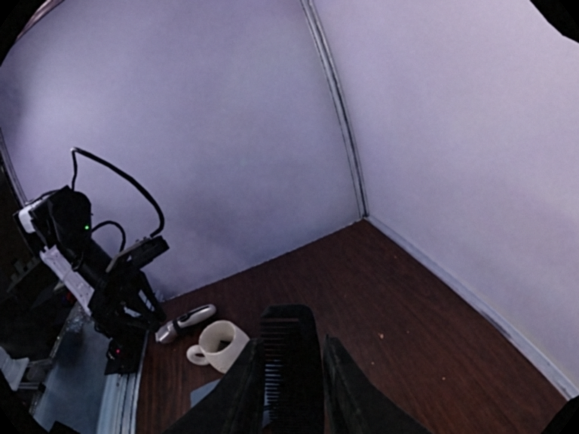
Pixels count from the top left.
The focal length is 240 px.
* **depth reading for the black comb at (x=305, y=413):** 9.1 cm
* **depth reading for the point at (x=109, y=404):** 31.4 cm
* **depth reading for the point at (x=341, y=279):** 51.7 cm
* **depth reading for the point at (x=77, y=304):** 74.5 cm
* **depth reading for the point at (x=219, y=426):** 3.9 cm
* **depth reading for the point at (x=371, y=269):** 51.4 cm
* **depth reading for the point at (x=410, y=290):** 42.4 cm
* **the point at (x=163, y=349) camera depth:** 45.8 cm
